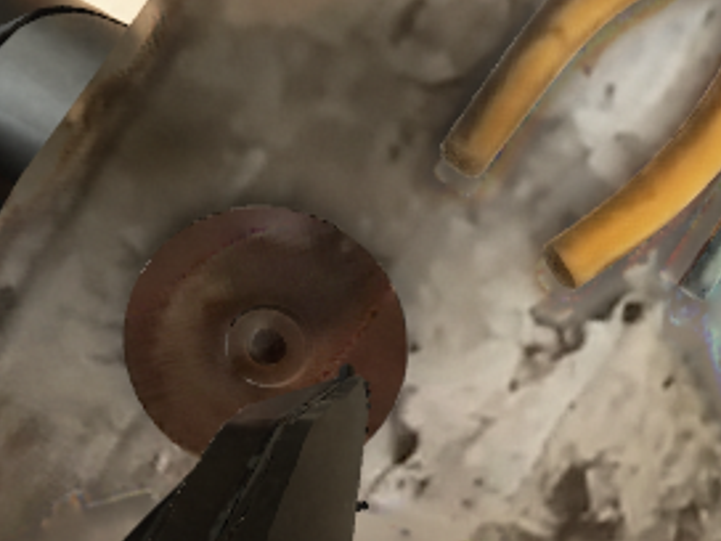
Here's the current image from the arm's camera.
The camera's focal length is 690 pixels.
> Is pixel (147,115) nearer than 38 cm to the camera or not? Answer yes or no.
Yes.
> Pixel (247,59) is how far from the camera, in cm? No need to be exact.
16 cm.
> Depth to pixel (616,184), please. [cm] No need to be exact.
16 cm.
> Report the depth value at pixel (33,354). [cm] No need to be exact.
17 cm.
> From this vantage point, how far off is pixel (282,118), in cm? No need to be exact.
16 cm.
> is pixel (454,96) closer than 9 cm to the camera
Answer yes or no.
No.
